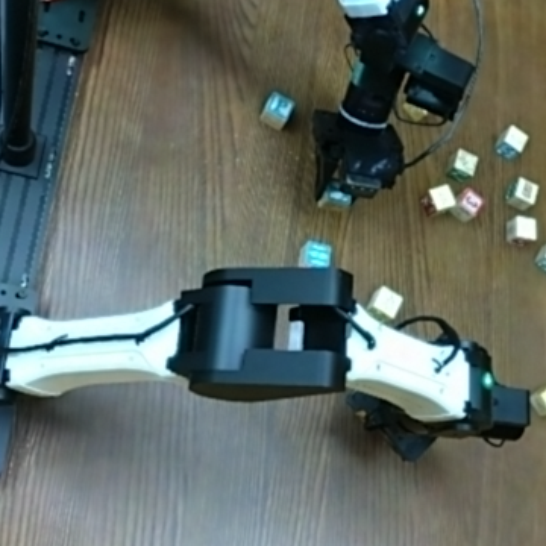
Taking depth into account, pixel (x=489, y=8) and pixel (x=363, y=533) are 31.4 inches apart.
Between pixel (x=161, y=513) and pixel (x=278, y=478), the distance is 5.5 inches.
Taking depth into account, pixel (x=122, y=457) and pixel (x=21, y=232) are 10.7 inches apart.
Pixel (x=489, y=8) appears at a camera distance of 51.7 inches.
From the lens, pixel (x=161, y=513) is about 38.0 inches away.
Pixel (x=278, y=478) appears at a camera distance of 39.9 inches.
